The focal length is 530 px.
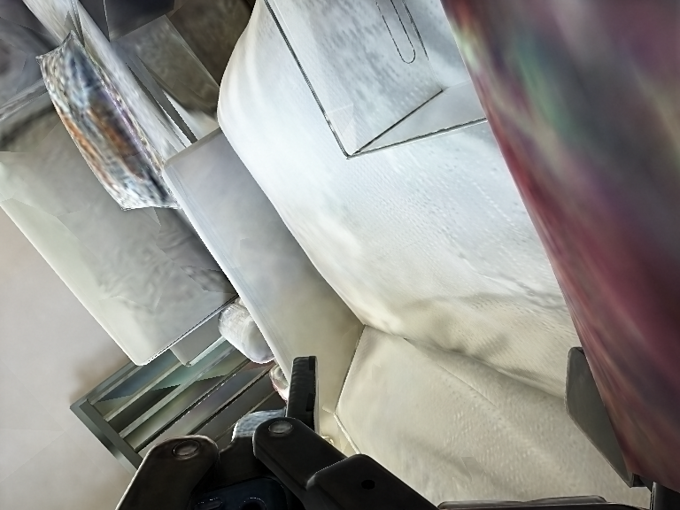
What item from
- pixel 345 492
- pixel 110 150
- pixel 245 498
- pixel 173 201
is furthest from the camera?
pixel 173 201

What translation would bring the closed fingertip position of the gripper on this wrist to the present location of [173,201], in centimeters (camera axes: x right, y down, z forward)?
(-48.2, -18.2, 128.1)

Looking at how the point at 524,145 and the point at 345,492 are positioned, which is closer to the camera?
the point at 524,145

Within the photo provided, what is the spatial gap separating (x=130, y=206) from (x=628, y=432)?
5.445 feet

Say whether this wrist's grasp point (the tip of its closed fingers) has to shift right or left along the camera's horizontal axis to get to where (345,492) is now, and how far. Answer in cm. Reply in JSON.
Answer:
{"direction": "left", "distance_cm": 3.0}

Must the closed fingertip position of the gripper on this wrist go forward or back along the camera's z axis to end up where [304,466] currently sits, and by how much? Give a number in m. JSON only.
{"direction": "back", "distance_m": 0.069}

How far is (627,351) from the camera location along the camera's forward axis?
5.2 cm

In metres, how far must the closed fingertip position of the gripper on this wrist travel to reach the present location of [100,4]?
0.934

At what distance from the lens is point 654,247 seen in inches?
1.64

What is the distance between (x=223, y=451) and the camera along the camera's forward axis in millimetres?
115

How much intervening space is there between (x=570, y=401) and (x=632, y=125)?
5.52 inches

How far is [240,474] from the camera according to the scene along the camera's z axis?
0.349ft

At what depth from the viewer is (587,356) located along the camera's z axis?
0.065 m

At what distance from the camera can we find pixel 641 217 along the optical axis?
41 millimetres

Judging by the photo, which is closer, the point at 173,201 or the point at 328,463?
the point at 328,463

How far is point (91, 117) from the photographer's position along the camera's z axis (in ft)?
4.288

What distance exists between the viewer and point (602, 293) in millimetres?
51

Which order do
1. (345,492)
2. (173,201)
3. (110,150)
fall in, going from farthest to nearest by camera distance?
1. (173,201)
2. (110,150)
3. (345,492)

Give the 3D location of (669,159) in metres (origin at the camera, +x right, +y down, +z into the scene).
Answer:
(0.023, -0.007, 0.036)

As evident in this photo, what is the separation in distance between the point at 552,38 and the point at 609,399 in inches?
1.70

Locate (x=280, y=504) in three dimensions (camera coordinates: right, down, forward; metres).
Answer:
(-0.012, 0.051, 0.109)

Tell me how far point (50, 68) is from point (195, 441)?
1476 millimetres

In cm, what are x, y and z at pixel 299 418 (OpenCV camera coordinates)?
(-0.9, 3.7, 12.1)

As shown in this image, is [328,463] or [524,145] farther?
[328,463]

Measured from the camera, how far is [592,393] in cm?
14.5
